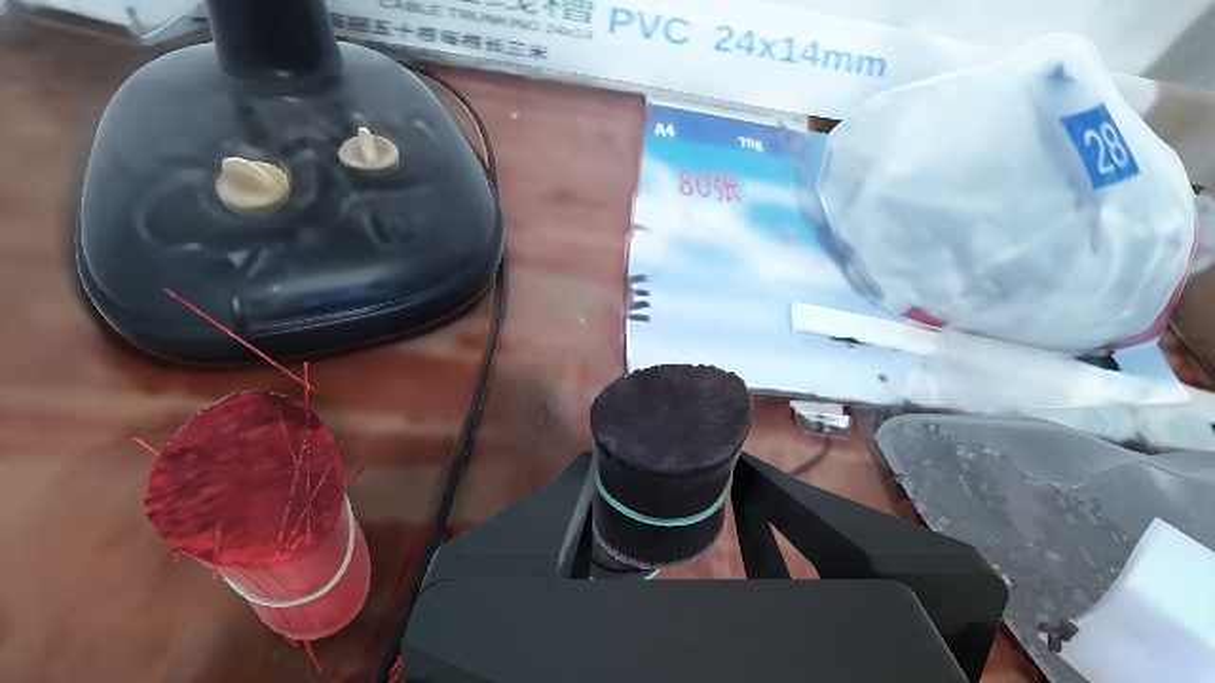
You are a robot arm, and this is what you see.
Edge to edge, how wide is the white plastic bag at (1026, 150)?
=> approx. 232 mm
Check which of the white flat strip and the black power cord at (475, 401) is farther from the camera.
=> the white flat strip
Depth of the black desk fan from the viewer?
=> approx. 293 mm
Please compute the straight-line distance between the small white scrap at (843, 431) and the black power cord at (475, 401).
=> approx. 197 mm
